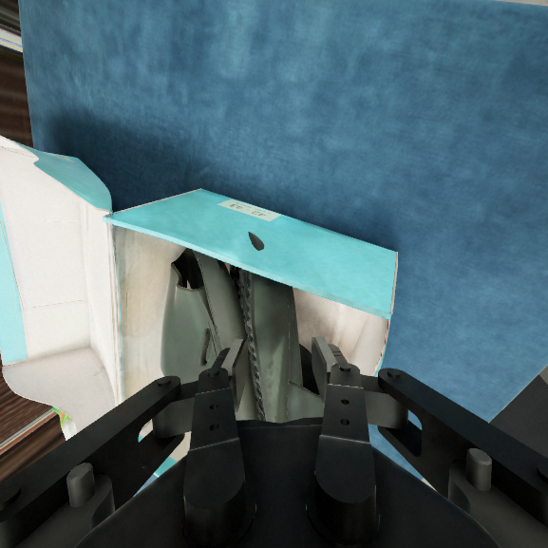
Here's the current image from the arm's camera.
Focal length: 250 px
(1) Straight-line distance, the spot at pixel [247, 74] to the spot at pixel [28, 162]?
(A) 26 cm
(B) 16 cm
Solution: A
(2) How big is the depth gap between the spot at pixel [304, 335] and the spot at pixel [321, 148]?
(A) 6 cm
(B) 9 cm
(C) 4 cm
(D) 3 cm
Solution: A
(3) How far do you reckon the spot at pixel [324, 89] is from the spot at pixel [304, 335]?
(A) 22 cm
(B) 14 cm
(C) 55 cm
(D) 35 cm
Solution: A
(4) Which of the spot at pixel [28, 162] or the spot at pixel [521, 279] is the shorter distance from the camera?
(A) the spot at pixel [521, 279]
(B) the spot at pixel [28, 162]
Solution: A
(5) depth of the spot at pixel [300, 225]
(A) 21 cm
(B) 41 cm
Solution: A
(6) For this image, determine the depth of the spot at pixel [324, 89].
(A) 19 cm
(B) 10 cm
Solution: A
